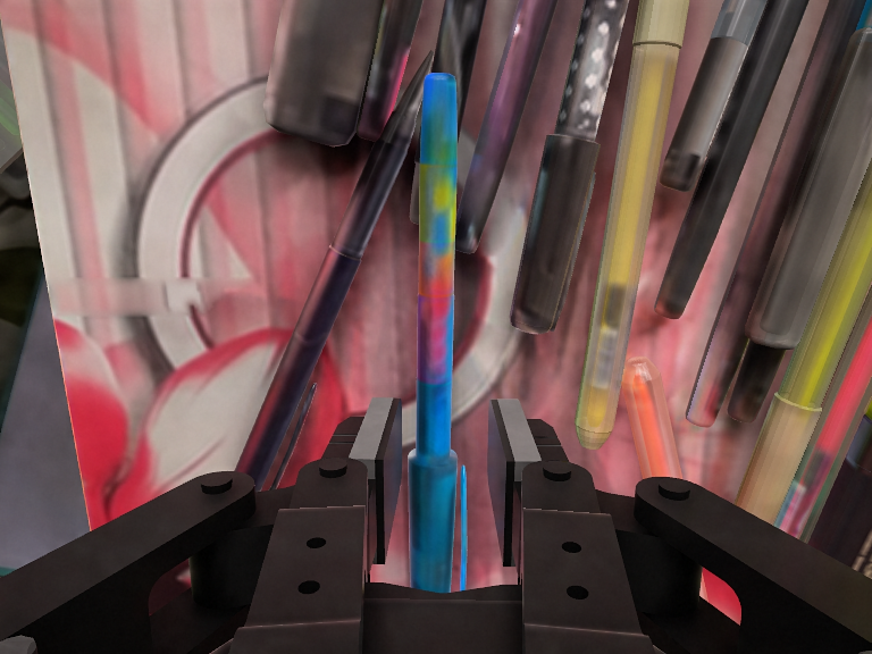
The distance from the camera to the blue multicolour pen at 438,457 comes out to 167 millimeters.
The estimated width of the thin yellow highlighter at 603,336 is 10 millimeters.
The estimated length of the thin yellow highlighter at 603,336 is 99 millimeters.
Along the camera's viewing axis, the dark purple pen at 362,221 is 156 millimeters out.
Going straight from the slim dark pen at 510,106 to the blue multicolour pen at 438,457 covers 88 millimeters.
